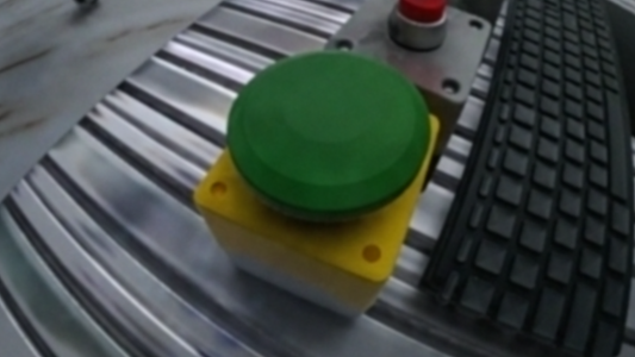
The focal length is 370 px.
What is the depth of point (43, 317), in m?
0.146
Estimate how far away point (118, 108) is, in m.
0.238
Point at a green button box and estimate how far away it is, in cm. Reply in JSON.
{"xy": [293, 200], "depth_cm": 9.0}
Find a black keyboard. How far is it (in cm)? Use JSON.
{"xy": [570, 185], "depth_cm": 15.4}
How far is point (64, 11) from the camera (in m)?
0.339
